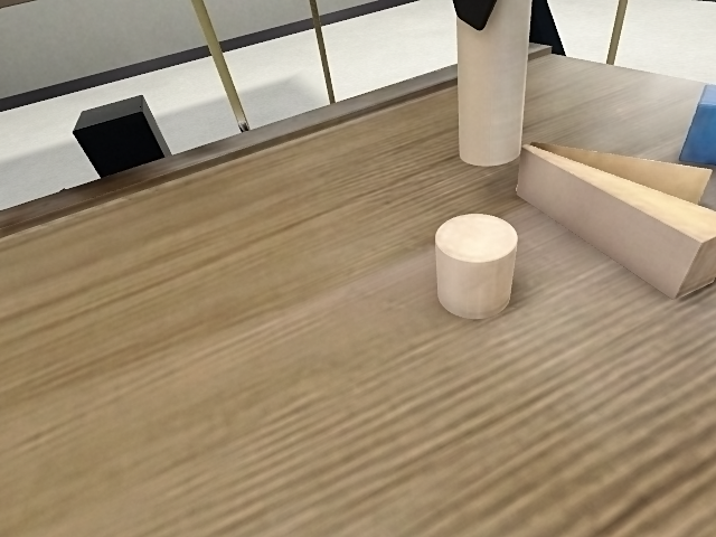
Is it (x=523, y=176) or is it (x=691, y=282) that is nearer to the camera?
(x=691, y=282)

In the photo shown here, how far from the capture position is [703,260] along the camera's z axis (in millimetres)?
142

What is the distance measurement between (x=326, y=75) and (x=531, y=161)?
5.603ft

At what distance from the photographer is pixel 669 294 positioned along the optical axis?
153mm

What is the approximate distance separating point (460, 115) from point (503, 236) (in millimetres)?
75

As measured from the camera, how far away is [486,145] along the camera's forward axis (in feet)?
0.632

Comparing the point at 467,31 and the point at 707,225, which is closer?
the point at 707,225

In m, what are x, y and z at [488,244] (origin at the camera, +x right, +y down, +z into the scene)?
(0.046, -0.009, 0.148)

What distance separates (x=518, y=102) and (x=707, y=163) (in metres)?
0.114

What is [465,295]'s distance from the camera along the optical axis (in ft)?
0.506

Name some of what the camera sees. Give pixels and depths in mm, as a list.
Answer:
- tall wooden cylinder (482, 71): 173 mm
- wooden wedge (565, 188): 184 mm
- short wooden cylinder (473, 262): 143 mm

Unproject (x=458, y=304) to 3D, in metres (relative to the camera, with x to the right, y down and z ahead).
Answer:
(0.038, 0.014, 0.159)

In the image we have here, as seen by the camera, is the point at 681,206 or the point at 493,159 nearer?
the point at 681,206

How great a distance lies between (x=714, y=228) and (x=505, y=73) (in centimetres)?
9.5

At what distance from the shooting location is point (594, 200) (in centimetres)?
17.1

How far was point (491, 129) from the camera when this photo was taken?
7.36 inches

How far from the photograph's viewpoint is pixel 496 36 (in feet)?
0.536

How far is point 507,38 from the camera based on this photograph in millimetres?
164
